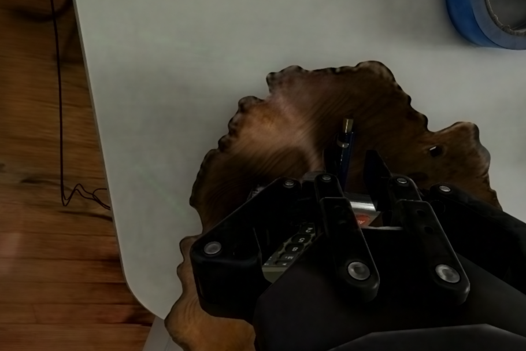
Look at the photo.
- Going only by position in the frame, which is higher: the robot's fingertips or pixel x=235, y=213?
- The robot's fingertips.
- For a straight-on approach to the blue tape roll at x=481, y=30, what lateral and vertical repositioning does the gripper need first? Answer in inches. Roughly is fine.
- 3 inches to the right, then 3 inches up.
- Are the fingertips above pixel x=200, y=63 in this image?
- No.
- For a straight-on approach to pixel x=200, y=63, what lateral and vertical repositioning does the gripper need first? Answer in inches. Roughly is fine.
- 4 inches to the left, then 2 inches up.
